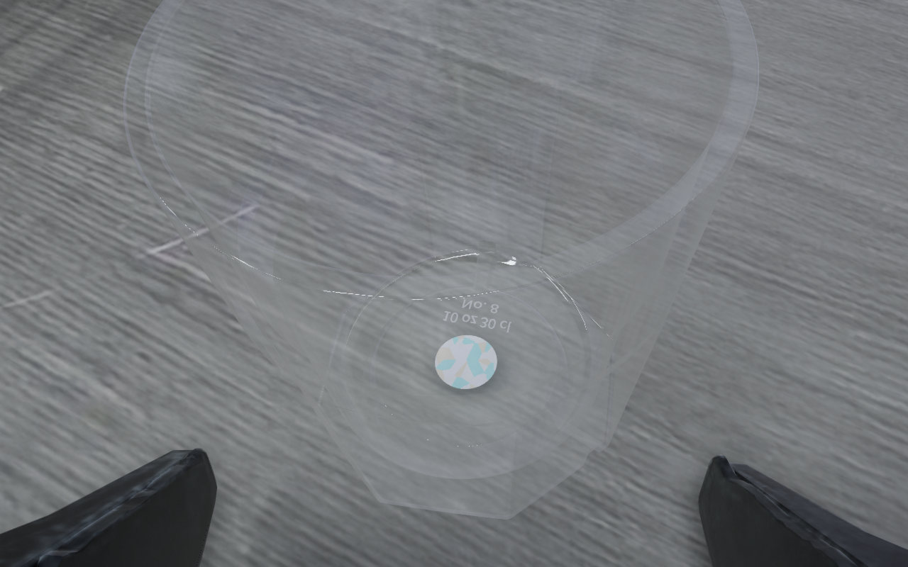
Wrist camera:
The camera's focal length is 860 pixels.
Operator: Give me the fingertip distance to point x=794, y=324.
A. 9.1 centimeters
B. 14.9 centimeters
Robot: A
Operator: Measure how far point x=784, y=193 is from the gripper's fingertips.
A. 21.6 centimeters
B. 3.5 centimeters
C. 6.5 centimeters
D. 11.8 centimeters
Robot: D
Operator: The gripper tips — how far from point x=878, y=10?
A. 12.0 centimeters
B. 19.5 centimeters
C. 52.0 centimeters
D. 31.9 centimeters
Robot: B
